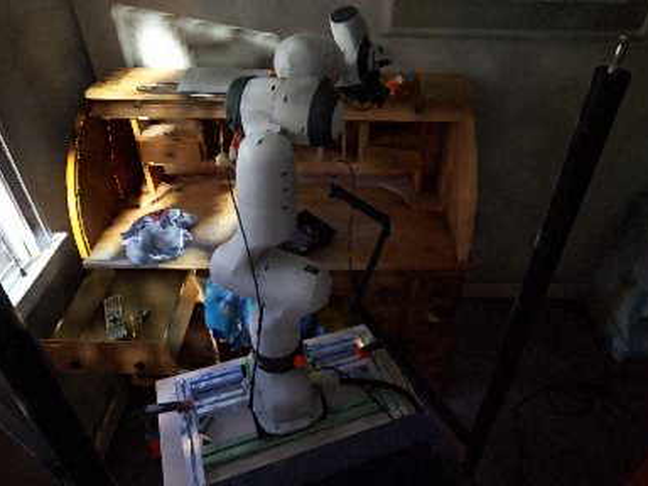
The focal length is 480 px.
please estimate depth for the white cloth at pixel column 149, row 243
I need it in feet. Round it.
Approximately 5 ft.

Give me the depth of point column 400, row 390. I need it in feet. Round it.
Approximately 4 ft.

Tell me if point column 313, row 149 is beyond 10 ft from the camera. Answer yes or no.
No.

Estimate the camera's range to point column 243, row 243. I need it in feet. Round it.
Approximately 3 ft.

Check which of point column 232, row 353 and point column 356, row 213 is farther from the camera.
Point column 232, row 353.

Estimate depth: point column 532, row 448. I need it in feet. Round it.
Approximately 6 ft.

